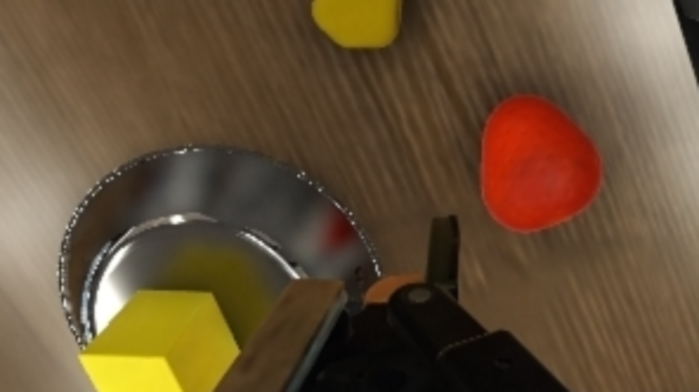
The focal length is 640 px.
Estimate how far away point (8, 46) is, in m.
0.238
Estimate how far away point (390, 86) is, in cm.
23.8
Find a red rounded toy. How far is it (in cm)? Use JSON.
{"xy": [549, 164], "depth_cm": 20.3}
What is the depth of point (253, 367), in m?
0.094
